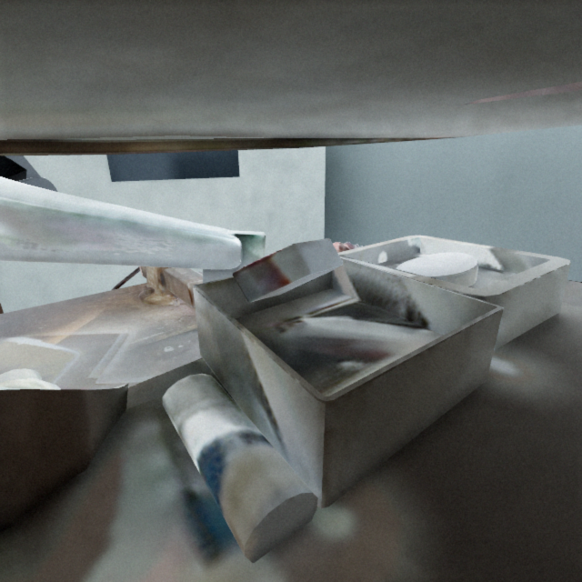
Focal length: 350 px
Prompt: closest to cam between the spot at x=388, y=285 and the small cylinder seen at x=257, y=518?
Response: The closer one is the small cylinder seen at x=257, y=518.

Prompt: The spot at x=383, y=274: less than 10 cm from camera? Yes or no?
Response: No.

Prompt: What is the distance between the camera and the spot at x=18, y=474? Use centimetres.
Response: I'd say 7.4 cm.

